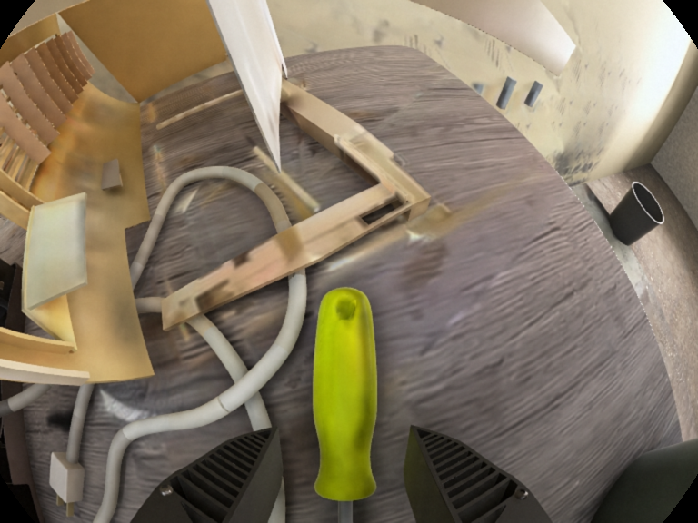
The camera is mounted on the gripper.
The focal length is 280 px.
how far away is the white power cord at (278, 352) from the camera in this shot
approximately 115 millimeters
What distance is the yellow-green screwdriver at (338, 358) from the camera at?
approximately 100 millimeters
Measure pixel (533, 294) to the white power cord at (278, 352), straight line.
approximately 140 millimeters
